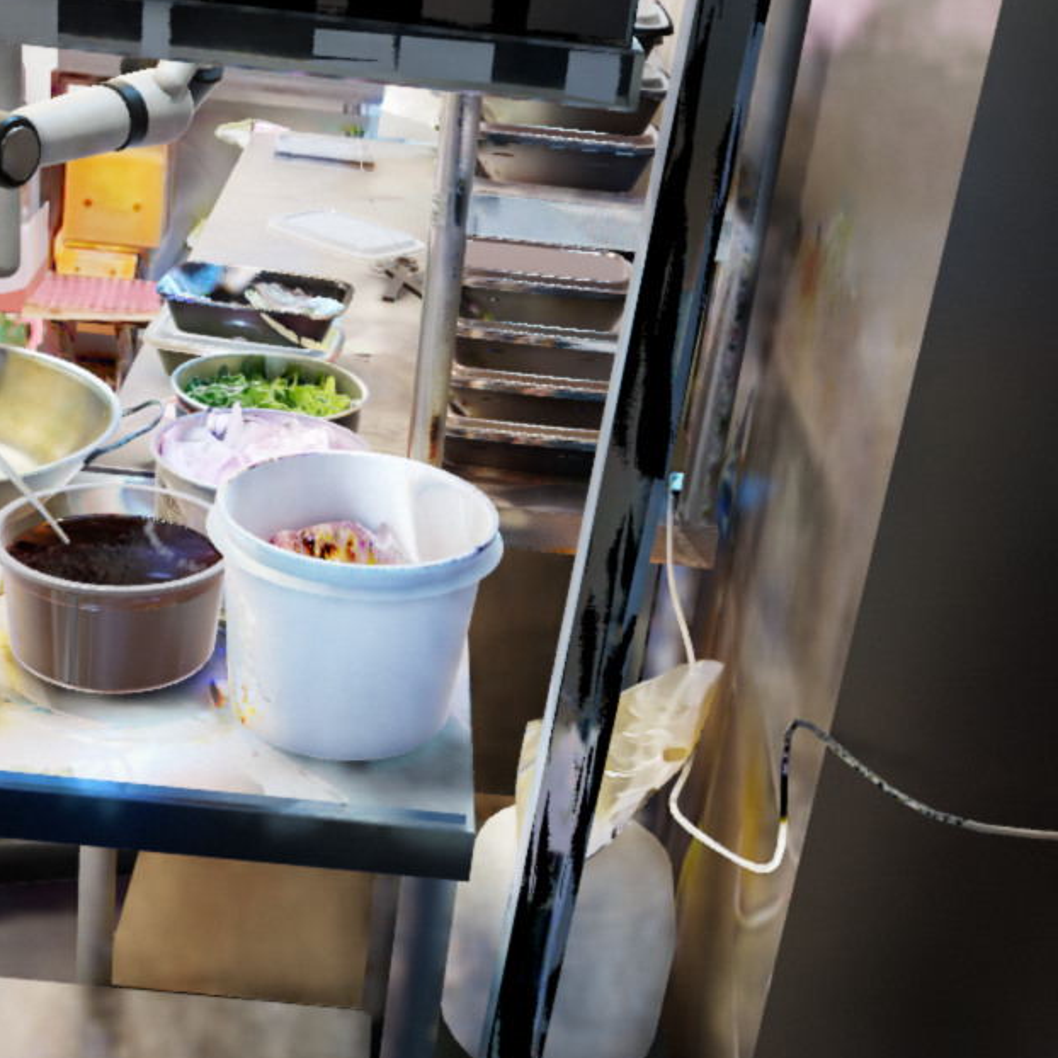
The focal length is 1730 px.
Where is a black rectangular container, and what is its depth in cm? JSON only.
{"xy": [191, 310], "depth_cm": 176.8}
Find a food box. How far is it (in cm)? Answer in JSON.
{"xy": [557, 165], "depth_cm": 152.0}
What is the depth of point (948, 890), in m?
1.28
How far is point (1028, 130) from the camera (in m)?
1.05
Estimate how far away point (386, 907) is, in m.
1.72
